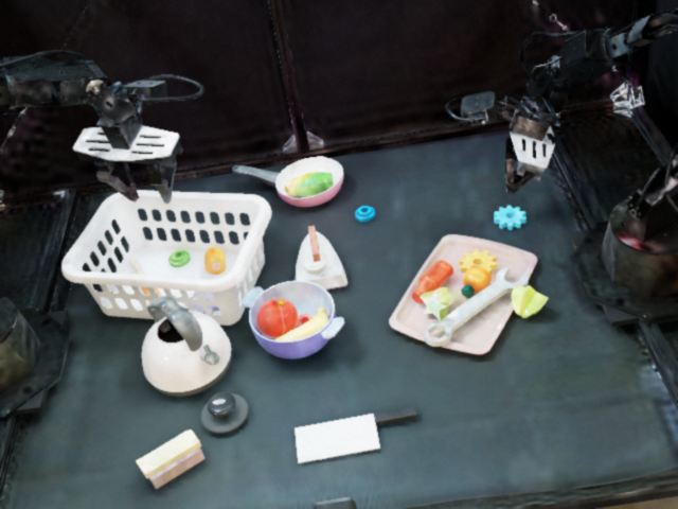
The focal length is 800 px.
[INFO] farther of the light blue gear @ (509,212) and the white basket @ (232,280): the light blue gear
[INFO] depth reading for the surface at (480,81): 1.415m
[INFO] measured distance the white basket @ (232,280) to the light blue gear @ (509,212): 0.462m
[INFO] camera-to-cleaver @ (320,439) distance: 0.990m
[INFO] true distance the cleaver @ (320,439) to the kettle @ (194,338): 0.209m
